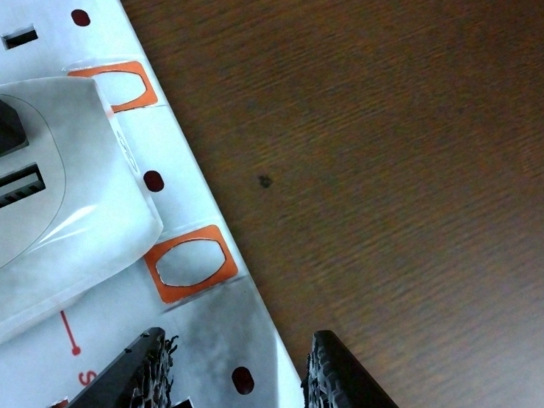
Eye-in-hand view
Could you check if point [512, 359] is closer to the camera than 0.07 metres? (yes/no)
No.
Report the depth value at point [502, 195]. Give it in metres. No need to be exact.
Approx. 0.15 metres.
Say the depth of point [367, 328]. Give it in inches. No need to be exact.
Approx. 5 inches.
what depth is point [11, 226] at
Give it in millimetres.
Approx. 82 millimetres.
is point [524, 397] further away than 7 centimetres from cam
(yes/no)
Yes.
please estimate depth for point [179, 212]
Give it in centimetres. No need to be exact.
Approx. 12 centimetres.
